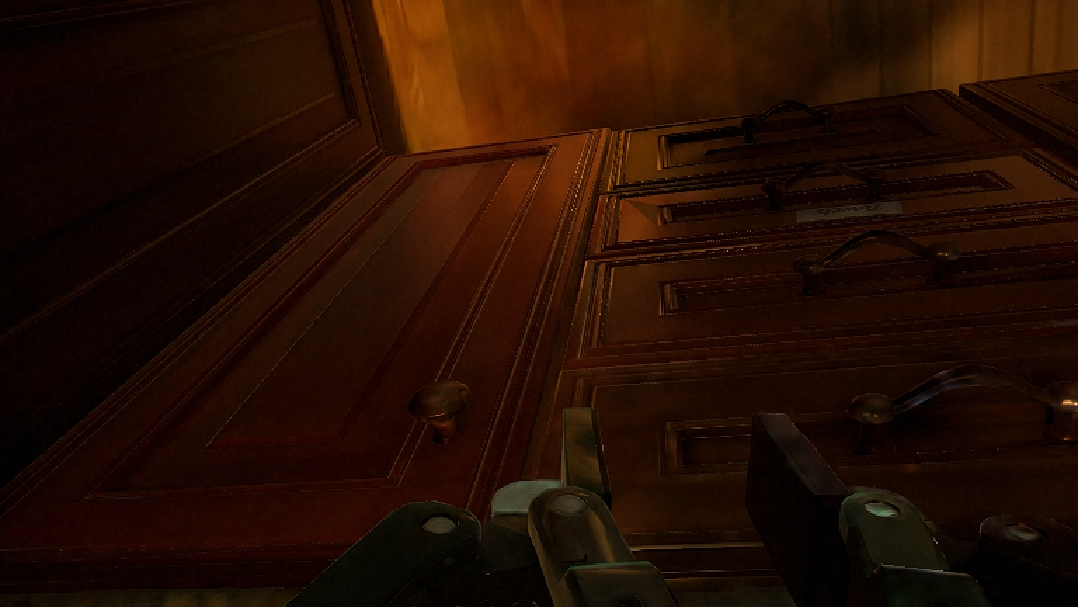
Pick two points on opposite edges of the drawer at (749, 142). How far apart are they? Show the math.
Actual span ≈ 36.5 cm
Edge pixels: (606, 160), (988, 114)
Span in pixels = √((988 − 606)² + (160 − 114)²) = 385 px
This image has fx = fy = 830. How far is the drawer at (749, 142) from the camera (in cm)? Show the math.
Distance = focal length × actual span ÷ span in pixels = 830 × 36.5 ÷ 385 = 78.7 cm
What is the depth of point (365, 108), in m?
0.98
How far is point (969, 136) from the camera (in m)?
0.73
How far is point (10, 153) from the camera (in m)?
0.46
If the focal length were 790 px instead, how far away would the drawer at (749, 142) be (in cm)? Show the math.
Distance = focal length × actual span ÷ span in pixels = 790 × 36.5 ÷ 385 = 74.9 cm
